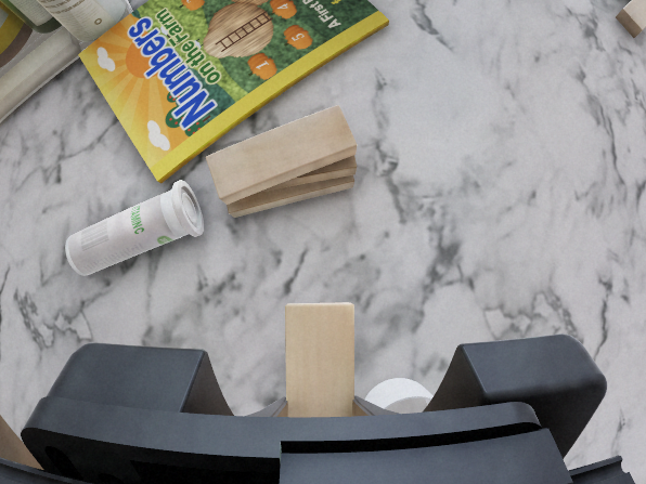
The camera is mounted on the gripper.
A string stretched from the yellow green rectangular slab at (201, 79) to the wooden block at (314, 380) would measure 20.5 centimetres.
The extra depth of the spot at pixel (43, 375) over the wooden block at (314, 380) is 9.3 centimetres.
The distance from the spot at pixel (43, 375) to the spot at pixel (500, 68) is 39.3 centimetres.
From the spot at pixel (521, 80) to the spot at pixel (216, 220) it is 23.1 centimetres.
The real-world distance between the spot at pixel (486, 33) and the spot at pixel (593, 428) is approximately 29.2 centimetres.
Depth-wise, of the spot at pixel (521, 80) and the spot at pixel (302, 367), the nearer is the spot at pixel (302, 367).
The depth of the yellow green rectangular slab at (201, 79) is 24.8 centimetres.
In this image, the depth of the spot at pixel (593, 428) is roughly 22.4 centimetres.
